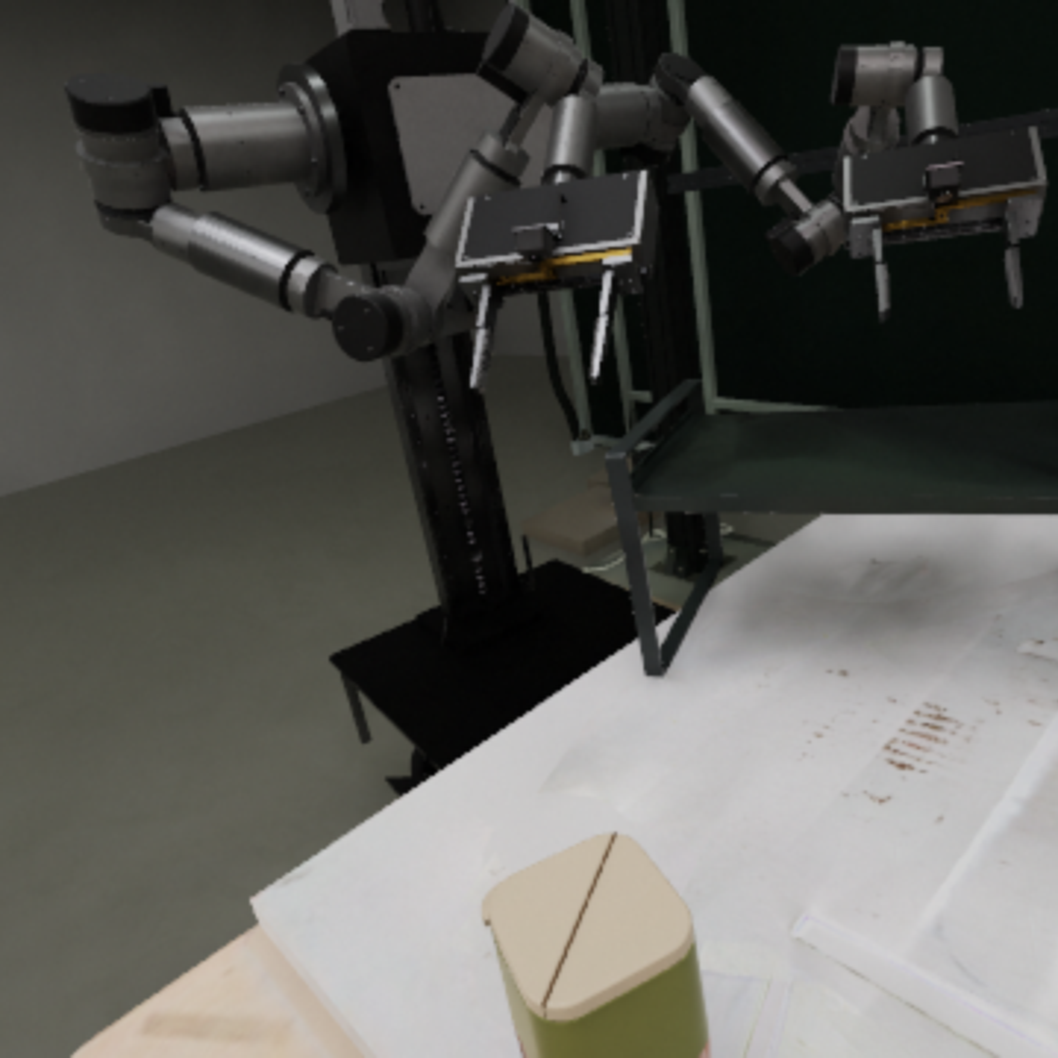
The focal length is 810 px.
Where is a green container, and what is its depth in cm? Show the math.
Location: (624, 968)
Edge pixels: (499, 969), (695, 939)
Span in the image = √((695 − 499)² + (969 − 939)²) = 198 px
True span ≈ 6.5 cm
Distance from the camera = focal length × true span ÷ span in the image = 810 × 6.5 ÷ 198 = 26.6 cm
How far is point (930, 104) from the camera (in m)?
0.753
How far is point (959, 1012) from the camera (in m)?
0.346
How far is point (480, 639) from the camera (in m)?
1.380
